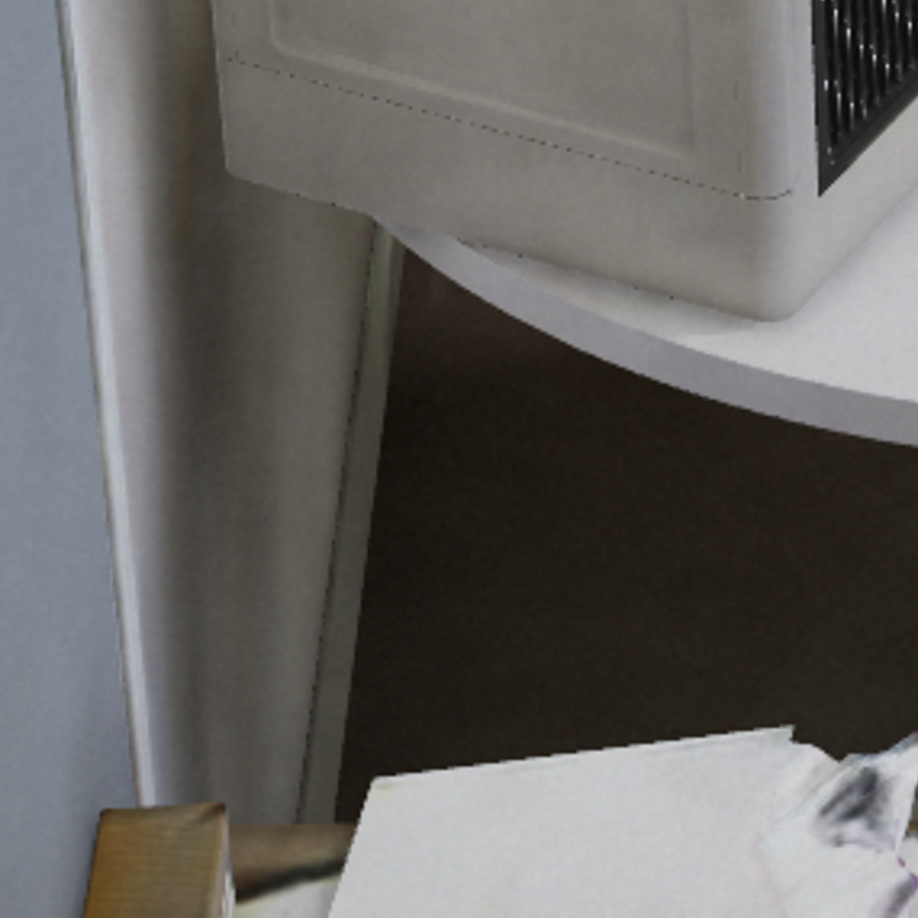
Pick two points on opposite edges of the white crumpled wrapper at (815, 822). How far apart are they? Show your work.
Actual size ≈ 5.4 cm
Edges: (766, 822), (907, 822)
Size in pixels = 907 - 766 = 141 px
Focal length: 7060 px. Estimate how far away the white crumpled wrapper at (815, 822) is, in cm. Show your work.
Depth = focal length × actual size / size in pixels = 7060 × 5.4 / 141 = 270.4 cm
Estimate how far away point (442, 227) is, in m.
3.209
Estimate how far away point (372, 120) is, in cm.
319.6
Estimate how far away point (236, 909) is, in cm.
267.6
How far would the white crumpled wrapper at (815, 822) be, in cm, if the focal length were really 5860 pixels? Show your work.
Depth = focal length × actual size / size in pixels = 5860 × 5.4 / 141 = 224.4 cm
